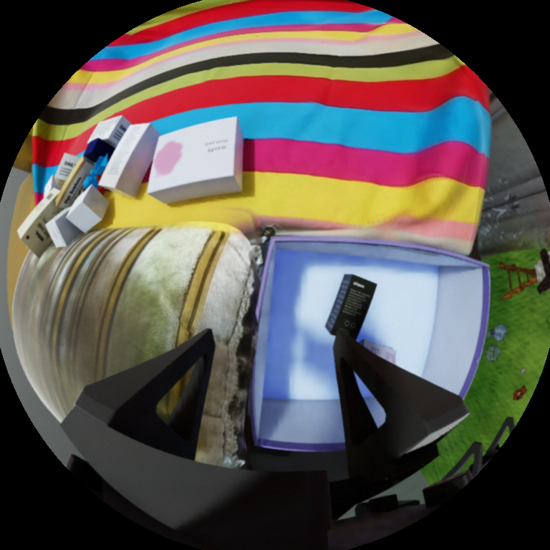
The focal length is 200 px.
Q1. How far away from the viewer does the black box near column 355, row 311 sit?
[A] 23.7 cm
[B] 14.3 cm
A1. [A] 23.7 cm

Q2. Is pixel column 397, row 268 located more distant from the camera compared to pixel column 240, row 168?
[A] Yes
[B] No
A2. [A] Yes

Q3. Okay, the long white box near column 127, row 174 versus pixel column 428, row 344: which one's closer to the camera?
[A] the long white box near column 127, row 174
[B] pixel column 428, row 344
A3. [A] the long white box near column 127, row 174

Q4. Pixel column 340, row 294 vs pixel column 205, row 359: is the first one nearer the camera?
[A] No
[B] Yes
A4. [A] No

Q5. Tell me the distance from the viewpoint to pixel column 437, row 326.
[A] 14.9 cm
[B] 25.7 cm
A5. [B] 25.7 cm

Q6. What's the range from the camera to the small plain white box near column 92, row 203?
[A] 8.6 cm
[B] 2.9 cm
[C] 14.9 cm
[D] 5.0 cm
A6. [C] 14.9 cm

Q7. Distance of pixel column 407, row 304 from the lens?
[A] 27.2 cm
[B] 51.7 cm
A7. [A] 27.2 cm

